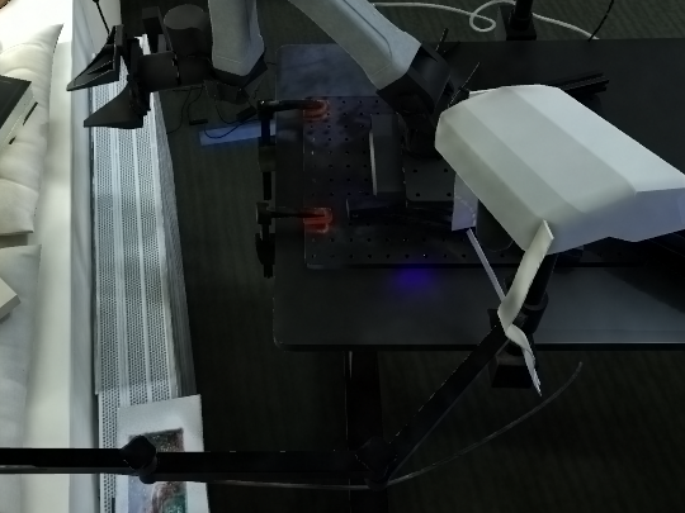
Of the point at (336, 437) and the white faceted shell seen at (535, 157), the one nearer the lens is the white faceted shell seen at (535, 157).
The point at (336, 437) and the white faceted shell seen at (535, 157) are 116.9 cm apart.
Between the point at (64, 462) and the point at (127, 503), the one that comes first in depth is the point at (64, 462).
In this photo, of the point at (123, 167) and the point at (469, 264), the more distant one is the point at (123, 167).
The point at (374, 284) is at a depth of 114.1 cm.
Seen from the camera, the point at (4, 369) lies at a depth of 100.3 cm.
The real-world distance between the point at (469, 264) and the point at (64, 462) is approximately 56.4 cm.
